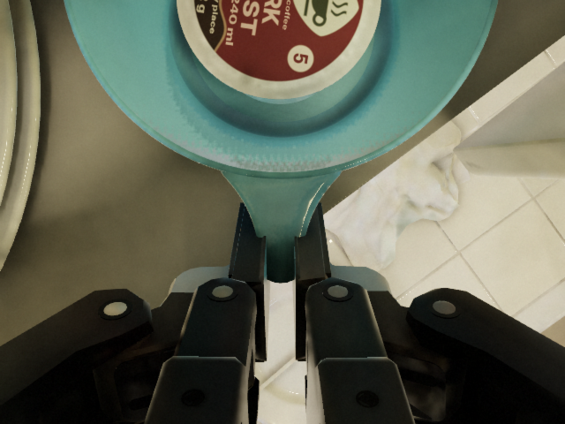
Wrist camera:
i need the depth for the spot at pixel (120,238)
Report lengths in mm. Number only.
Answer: 193
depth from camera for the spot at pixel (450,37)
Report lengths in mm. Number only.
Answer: 139
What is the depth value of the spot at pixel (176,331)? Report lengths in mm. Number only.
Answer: 102
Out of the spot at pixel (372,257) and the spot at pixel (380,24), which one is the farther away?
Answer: spot at pixel (372,257)
